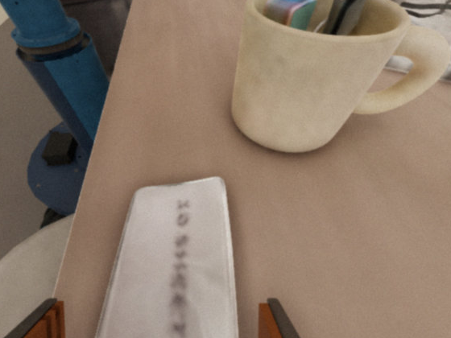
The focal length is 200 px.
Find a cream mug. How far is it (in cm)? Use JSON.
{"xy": [287, 108], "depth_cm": 13.0}
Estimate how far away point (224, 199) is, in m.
0.117
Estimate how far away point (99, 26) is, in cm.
126.2
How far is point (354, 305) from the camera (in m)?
0.106
